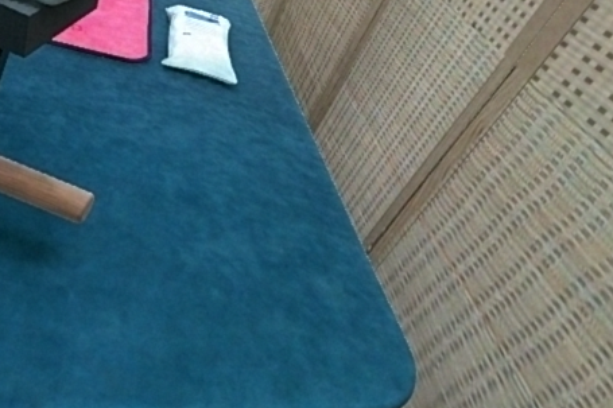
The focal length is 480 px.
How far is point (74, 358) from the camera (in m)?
0.34
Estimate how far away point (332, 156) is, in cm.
122.2
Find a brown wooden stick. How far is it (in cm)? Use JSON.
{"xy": [49, 190], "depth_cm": 36.0}
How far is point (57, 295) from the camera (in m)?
0.37
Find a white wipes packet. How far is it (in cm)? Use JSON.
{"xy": [190, 31], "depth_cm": 73.6}
